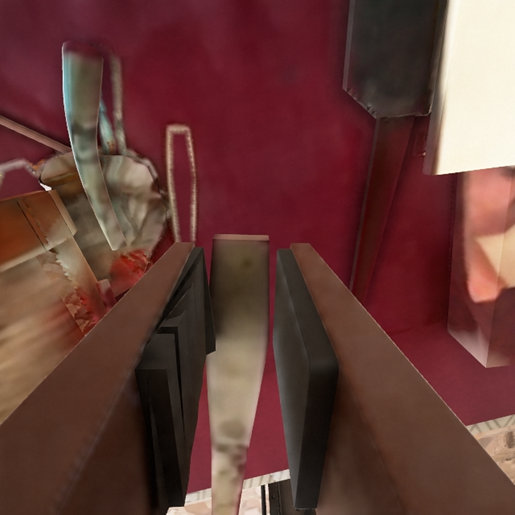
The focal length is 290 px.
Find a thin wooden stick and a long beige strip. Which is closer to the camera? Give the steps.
Thin wooden stick: pixel (31, 133), depth ≈ 15.7 cm
Long beige strip: pixel (234, 364), depth ≈ 7.6 cm
Comparison: 7.6 < 15.7
Closer: long beige strip
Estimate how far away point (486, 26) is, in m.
0.110
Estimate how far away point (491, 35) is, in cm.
11.1
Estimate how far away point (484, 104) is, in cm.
12.0
